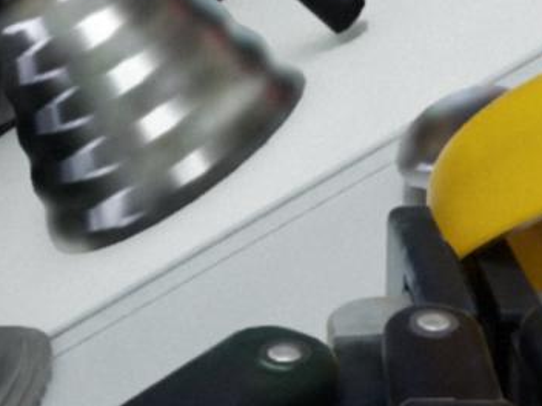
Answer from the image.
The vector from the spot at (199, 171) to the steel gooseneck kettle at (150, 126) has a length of 3.0 centimeters.
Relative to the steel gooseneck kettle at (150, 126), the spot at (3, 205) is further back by 19.3 centimeters.
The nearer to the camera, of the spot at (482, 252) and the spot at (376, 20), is the spot at (482, 252).
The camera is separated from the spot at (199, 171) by 47.8 centimeters.
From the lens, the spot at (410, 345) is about 11.8 centimeters away.
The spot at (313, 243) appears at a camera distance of 36.7 centimeters.
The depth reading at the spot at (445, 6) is 50.9 centimeters.
